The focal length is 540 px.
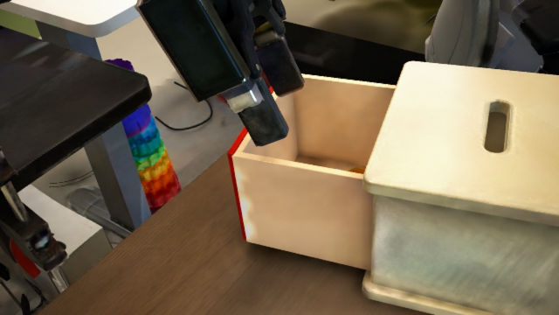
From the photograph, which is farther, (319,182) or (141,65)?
(141,65)

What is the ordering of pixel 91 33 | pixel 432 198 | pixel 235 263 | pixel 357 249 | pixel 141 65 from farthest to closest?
1. pixel 141 65
2. pixel 91 33
3. pixel 235 263
4. pixel 357 249
5. pixel 432 198

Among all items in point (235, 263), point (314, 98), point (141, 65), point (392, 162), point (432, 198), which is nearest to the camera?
point (432, 198)

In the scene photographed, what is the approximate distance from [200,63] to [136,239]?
231 millimetres

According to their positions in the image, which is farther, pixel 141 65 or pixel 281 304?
pixel 141 65

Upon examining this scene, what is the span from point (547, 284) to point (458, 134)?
0.346 ft

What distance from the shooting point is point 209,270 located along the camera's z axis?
0.421m

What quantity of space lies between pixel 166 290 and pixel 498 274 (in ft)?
0.771

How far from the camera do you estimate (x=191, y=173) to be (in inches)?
62.10

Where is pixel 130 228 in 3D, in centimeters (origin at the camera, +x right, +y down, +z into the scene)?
(-37.2, 17.8, 135.0)

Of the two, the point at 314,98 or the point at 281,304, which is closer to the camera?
the point at 281,304

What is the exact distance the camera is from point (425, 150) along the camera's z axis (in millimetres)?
340

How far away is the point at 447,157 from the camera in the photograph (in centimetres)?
33.3

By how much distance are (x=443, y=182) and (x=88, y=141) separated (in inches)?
12.84

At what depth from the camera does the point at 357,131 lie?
1.507 ft

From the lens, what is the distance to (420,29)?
212.9 centimetres

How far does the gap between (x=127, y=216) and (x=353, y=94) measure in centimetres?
100.0

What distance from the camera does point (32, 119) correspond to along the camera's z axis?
0.503 m

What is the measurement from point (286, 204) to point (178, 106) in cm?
152.2

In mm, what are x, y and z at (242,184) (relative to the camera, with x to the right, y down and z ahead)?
(-27, 19, 388)

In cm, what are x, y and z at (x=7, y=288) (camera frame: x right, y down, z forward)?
(-65.5, 31.4, 130.2)

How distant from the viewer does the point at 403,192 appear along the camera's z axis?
31.6 cm

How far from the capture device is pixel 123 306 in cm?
40.1
